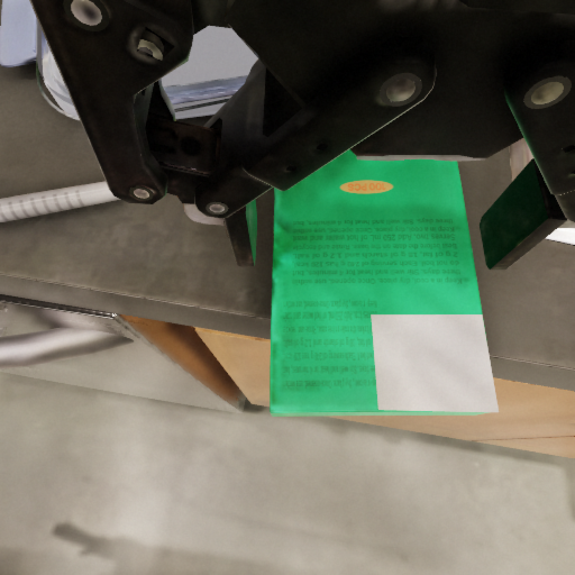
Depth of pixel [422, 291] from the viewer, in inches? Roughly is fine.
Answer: The camera is 7 in from pixel [422, 291].
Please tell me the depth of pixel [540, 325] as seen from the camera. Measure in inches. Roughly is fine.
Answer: Roughly 7 in from the viewpoint.
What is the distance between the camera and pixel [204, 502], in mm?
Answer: Close to 933 mm.
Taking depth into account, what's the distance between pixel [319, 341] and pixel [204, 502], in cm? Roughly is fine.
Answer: About 92 cm.
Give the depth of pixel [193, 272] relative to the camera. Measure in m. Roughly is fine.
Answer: Looks like 0.19 m.
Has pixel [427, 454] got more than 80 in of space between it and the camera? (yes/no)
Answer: No.
